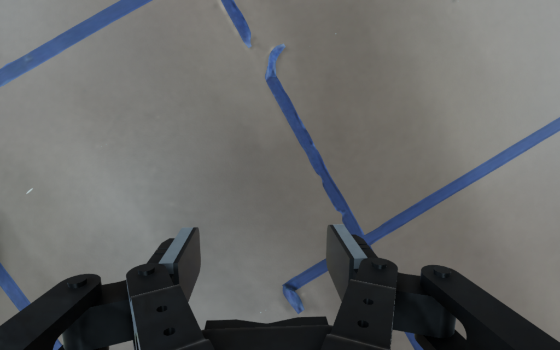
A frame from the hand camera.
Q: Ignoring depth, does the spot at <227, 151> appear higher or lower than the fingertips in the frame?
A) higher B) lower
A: A) higher
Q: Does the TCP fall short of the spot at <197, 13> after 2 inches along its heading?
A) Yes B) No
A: A) Yes
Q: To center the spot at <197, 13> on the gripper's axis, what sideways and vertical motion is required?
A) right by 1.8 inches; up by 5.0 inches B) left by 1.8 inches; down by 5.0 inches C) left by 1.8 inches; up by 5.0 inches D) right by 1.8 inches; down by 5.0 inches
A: C) left by 1.8 inches; up by 5.0 inches
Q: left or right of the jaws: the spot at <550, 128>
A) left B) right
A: B) right
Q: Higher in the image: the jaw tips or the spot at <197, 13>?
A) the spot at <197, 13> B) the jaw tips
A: A) the spot at <197, 13>
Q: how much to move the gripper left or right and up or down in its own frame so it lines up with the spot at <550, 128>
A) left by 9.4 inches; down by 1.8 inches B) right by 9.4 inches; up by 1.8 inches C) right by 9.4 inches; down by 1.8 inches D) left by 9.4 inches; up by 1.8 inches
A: B) right by 9.4 inches; up by 1.8 inches
